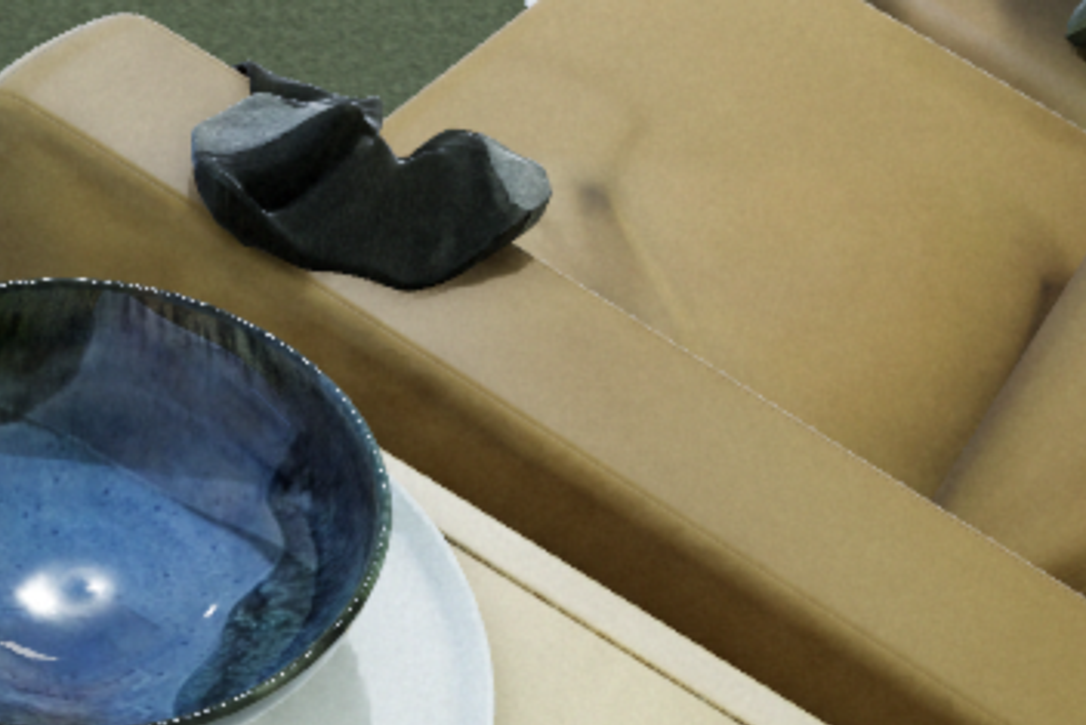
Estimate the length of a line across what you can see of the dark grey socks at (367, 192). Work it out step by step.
Real size ≈ 14.9 cm
Opposite edges: (191, 132), (511, 242)
Apparent size = √((511 − 191)² + (242 − 132)²) = 338 px
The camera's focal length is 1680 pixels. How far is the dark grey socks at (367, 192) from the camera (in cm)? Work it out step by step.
Depth = focal length × real size ÷ apparent size = 1680 × 14.9 ÷ 338 = 74.1 cm
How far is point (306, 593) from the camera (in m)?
0.554
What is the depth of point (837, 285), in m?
1.177
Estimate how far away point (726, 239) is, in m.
1.175
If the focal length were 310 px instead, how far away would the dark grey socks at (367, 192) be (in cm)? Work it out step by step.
Depth = focal length × real size ÷ apparent size = 310 × 14.9 ÷ 338 = 13.7 cm
